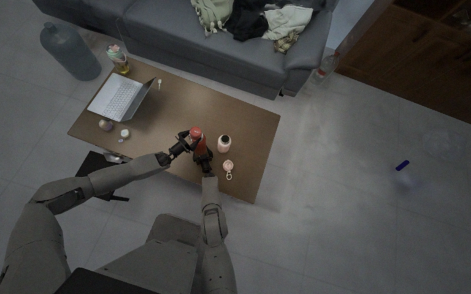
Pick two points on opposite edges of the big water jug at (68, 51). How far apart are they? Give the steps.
True size: about 27.3 cm
Edge pixels: (58, 62), (82, 38)
Apparent size = sqrt((82 - 58)^2 + (62 - 38)^2) = 34 px
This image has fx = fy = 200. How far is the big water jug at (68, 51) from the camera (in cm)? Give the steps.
Distance from the camera = focal length * true size / apparent size = 200 * 27.3 / 34 = 160.6 cm
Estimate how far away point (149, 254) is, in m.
0.55
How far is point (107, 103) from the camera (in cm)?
134.1
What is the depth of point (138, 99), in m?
1.26
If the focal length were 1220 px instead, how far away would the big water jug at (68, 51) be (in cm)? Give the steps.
Distance from the camera = focal length * true size / apparent size = 1220 * 27.3 / 34 = 979.6 cm
